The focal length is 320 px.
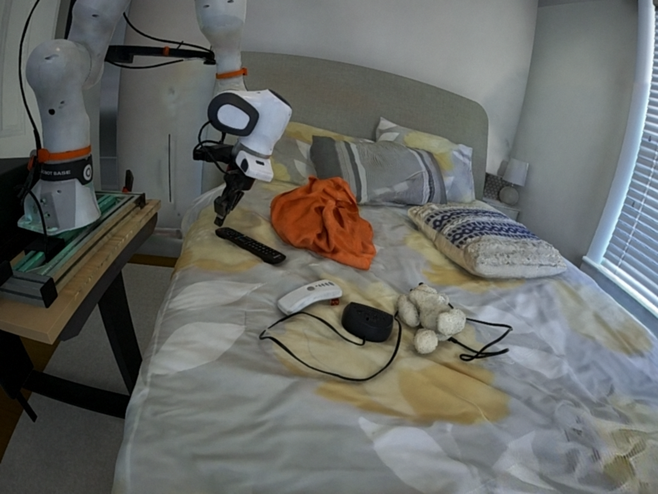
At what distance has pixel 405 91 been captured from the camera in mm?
1646

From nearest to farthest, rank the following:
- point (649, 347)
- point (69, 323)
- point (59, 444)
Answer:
point (69, 323) < point (649, 347) < point (59, 444)

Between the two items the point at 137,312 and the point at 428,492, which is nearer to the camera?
the point at 428,492

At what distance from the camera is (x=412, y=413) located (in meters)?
0.420

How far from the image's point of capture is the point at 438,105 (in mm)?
1700

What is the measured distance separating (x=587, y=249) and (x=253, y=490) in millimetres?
1962

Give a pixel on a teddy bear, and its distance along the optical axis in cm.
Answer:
(423, 295), 60.8 cm

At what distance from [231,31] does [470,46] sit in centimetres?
182.2

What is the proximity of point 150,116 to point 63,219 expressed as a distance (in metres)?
1.352

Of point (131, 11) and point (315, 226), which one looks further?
point (131, 11)

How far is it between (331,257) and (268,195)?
49.2 cm

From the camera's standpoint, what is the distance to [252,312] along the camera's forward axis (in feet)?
1.876

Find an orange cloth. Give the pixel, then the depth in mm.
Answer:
(333, 234), 759 mm

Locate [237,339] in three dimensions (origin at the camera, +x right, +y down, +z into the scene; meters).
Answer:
(-0.150, 0.152, 0.492)

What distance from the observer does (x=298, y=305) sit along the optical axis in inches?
23.15

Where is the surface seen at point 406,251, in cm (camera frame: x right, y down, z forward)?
(23.5, 1.5, 94.4)

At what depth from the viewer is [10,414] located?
63.9 centimetres

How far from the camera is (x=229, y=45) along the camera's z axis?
0.592 metres

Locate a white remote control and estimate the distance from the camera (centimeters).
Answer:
(312, 289), 62.1 centimeters

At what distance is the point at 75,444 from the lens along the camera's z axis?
2.249 feet

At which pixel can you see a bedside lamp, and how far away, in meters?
(518, 173), 1.845 meters
